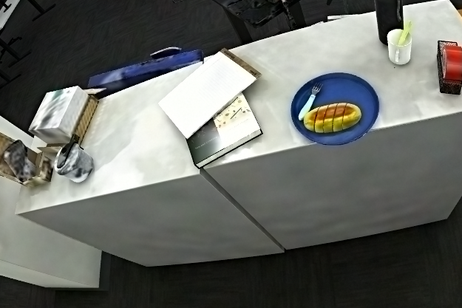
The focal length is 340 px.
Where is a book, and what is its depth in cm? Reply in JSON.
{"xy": [233, 116], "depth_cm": 97.6}
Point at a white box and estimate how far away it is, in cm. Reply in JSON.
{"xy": [69, 108], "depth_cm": 121.0}
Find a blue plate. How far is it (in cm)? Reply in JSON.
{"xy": [359, 97], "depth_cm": 86.9}
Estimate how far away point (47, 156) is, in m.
1.339
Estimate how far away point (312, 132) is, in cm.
88.2
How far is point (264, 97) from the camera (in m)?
0.999
